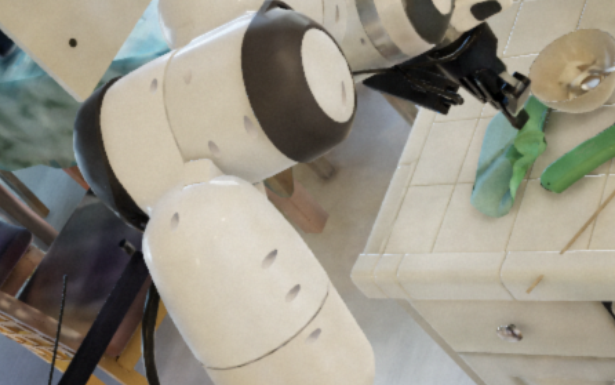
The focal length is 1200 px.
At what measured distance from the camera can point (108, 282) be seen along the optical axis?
265.2cm

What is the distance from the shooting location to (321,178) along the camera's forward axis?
3315 millimetres

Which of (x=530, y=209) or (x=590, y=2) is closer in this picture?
(x=530, y=209)

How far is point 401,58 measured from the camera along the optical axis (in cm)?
120.7

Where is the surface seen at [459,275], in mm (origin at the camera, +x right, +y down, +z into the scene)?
(192, 104, 1512)

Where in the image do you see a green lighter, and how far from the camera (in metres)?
(566,177), 1.483 metres

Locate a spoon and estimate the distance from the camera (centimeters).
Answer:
[590,82], 156.4 centimeters

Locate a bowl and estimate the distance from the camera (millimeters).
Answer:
(583,55), 1583 millimeters

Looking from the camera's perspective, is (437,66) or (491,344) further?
(491,344)

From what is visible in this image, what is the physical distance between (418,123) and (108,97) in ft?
3.003

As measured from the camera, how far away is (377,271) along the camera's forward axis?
1.600 m

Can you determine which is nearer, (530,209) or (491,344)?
(530,209)

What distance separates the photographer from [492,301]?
154.7 centimetres

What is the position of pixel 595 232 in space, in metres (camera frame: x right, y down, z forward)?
(0.343, 0.048, 1.430)

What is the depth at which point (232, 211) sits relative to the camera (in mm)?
797

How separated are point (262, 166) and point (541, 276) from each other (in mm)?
683

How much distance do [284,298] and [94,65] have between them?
599 mm

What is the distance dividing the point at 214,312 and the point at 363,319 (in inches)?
83.57

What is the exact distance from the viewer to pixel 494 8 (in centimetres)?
127.5

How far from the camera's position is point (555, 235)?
1463mm
